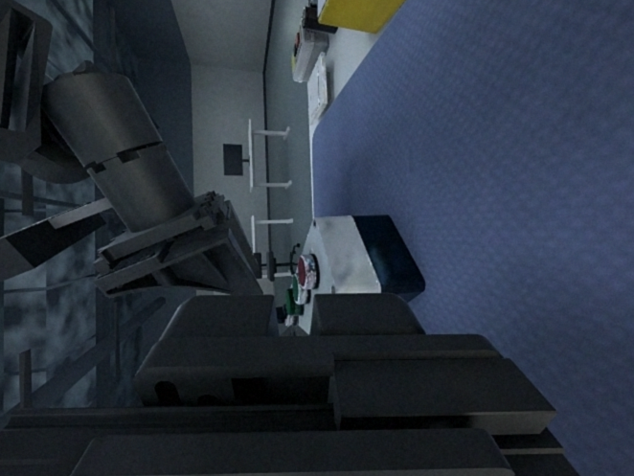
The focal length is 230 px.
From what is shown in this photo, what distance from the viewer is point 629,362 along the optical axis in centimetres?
9.1

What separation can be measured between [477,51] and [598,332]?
0.451 feet

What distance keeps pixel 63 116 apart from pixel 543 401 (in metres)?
0.233

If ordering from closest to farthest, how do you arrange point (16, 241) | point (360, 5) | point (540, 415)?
1. point (540, 415)
2. point (16, 241)
3. point (360, 5)

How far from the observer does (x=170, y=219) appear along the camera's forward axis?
169 millimetres

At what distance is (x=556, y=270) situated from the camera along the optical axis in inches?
4.16

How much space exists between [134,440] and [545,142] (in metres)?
0.153

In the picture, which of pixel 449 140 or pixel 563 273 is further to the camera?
pixel 449 140

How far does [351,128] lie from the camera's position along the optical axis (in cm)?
25.9

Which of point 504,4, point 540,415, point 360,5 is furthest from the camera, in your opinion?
point 360,5

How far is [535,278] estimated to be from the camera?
113 mm

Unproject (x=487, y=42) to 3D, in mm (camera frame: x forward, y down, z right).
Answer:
(120, -101, 85)

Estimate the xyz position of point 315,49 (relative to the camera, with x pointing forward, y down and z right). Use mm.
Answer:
(408, -357, -8)

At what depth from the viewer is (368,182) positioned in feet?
0.771

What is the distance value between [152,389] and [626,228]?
5.54 inches

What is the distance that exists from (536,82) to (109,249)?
262 mm

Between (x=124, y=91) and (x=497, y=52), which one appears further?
(x=124, y=91)

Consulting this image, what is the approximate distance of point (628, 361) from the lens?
0.091 m

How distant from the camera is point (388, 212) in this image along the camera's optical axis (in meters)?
0.208

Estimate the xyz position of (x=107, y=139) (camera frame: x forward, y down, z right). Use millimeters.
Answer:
(135, -67, -141)

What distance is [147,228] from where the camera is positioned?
165 millimetres

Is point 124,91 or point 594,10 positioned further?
point 124,91

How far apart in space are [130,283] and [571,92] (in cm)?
27.2
